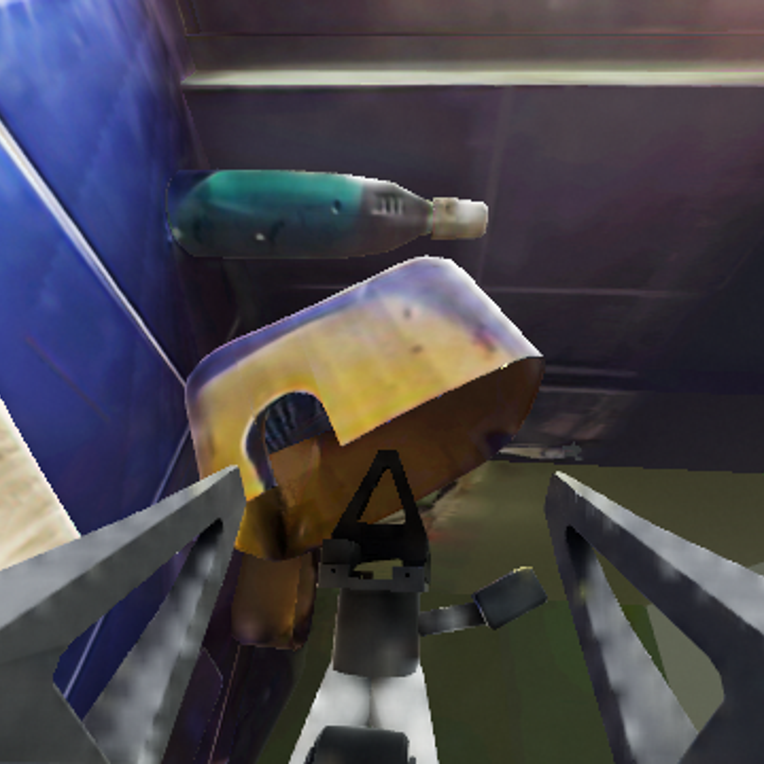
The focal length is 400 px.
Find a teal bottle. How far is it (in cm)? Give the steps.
Position in the image: (196, 217)
Endpoints: (168, 214), (432, 214)
Span in the image = 432 - 168 = 264 px
True span ≈ 22.6 cm
Depth = focal length * true span / span in the image = 400 * 22.6 / 264 = 34.2 cm
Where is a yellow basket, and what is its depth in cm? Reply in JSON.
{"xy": [436, 387], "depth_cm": 18.1}
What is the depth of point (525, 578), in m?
0.25
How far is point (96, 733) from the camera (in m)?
0.08
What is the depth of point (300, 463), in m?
0.33
